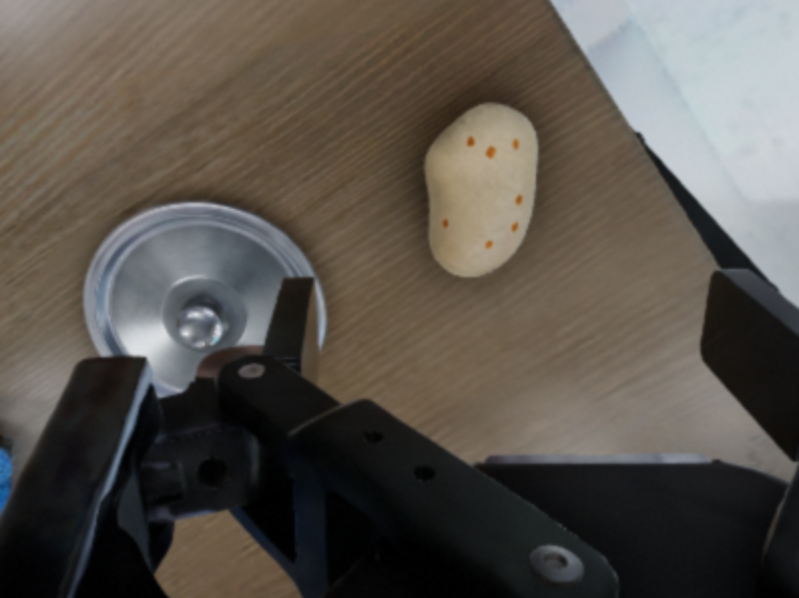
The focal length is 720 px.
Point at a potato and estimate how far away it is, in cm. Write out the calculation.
Pixel: (494, 143)
Endpoints: (481, 104), (481, 274)
Size in the image = 274 - 104 = 170 px
Real size ≈ 5.9 cm
Depth = focal length × real size / size in the image = 720 × 5.9 / 170 = 25.0 cm
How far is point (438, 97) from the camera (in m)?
0.259
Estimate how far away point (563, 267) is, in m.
0.281
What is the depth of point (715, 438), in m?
0.307
